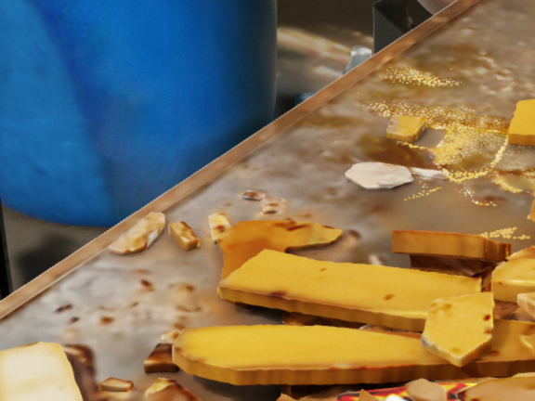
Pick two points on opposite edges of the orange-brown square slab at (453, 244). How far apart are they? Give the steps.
Actual span ≈ 6.2 cm
Edges: (391, 240), (511, 249)
Span in the image = √((511 - 391)² + (249 - 240)²) = 120 px
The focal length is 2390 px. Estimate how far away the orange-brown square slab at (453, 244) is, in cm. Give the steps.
Distance from the camera = focal length × actual span / span in the image = 2390 × 6.2 / 120 = 123.5 cm
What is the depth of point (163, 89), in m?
2.54
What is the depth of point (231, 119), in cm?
262.5
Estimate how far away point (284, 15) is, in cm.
304.2
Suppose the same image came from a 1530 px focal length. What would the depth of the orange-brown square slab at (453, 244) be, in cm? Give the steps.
Distance from the camera = focal length × actual span / span in the image = 1530 × 6.2 / 120 = 79.0 cm
